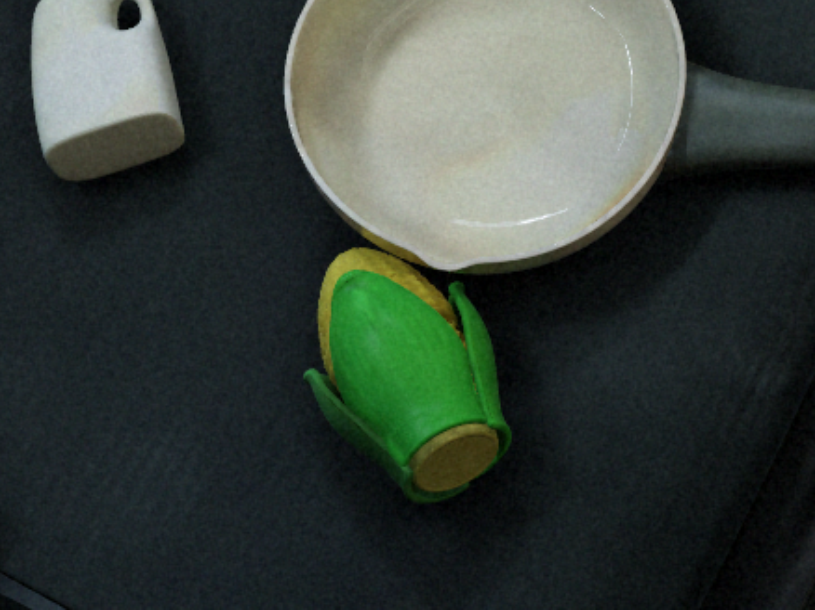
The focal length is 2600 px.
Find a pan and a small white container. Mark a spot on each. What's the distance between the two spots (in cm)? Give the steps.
Pan: at (480, 84), depth ≈ 78.3 cm
Small white container: at (112, 80), depth ≈ 78.4 cm
Gap across the image ≈ 11.1 cm
Depth gap = 78.4 - 78.3 = 0.1 cm
Total distance = √(gap across the image² + depth gap²) = √(11.1² + 0.1²) = 11.1 cm
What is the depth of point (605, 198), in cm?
76.5
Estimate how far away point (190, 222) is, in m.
0.788
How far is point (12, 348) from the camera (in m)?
0.776
